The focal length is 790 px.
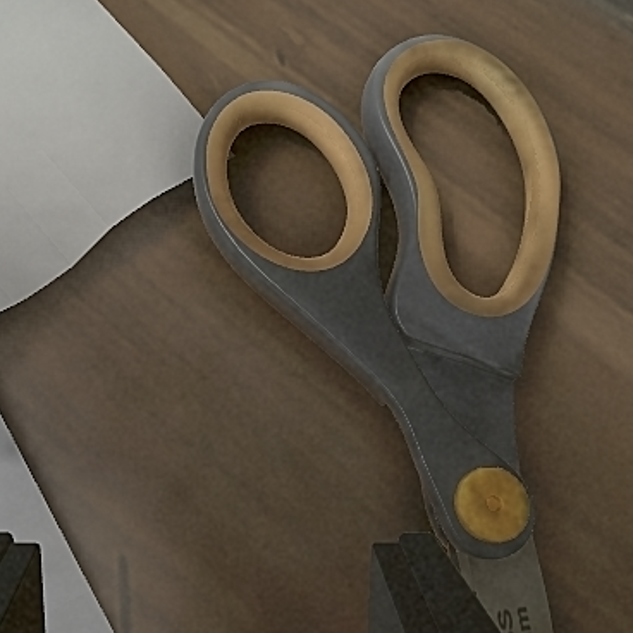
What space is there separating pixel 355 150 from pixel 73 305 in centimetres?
7.3

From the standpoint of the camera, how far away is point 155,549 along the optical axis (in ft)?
0.533

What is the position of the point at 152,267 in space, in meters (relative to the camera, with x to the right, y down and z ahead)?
(-0.038, -0.011, 0.182)

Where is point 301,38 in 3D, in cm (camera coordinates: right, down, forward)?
(-0.4, -7.1, 20.6)

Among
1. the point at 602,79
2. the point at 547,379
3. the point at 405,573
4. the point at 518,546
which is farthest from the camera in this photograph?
the point at 602,79

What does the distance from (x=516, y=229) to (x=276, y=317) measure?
61 mm

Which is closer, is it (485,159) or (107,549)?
(107,549)

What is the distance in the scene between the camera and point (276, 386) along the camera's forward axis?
0.176 metres

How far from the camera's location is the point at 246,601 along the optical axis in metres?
0.161

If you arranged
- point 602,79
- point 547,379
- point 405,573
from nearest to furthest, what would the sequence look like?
1. point 405,573
2. point 547,379
3. point 602,79

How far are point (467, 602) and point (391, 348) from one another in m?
0.096

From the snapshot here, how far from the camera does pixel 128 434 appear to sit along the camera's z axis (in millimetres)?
170

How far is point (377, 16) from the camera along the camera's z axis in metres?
0.210

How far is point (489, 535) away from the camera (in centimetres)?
15.8

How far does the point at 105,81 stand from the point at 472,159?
91 mm

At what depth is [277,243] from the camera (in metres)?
0.187

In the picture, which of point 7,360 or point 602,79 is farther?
point 602,79

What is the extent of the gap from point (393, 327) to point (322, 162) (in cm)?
4.9

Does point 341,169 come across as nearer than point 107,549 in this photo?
No

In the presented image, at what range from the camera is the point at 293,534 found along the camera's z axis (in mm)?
166

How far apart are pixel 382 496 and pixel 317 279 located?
0.158ft

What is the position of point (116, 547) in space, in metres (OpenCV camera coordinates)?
(-0.042, 0.049, 0.162)

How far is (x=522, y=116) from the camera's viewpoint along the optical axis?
19.0 cm
